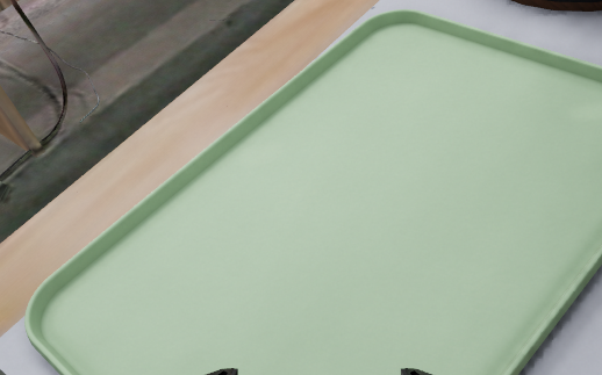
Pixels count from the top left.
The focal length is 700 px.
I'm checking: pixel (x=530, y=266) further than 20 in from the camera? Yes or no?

No.

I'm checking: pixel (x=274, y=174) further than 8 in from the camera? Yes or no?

Yes.

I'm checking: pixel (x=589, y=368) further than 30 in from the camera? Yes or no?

No.

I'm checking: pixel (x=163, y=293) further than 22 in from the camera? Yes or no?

No.

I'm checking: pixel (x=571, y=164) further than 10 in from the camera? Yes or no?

Yes.

